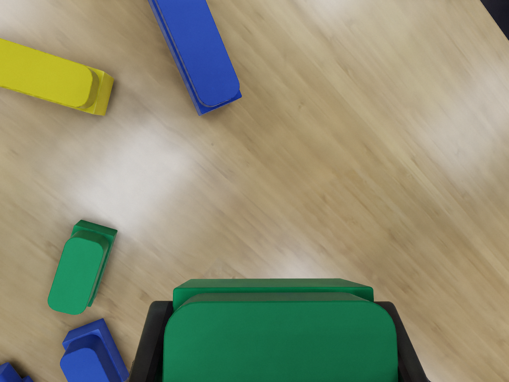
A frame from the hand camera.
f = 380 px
Is the green block at column 88, row 268 or is the long blue block at column 205, row 78 the farther one from the camera?
green block
Along its longest axis, how long is the green block at column 88, row 268? (in m)
0.071
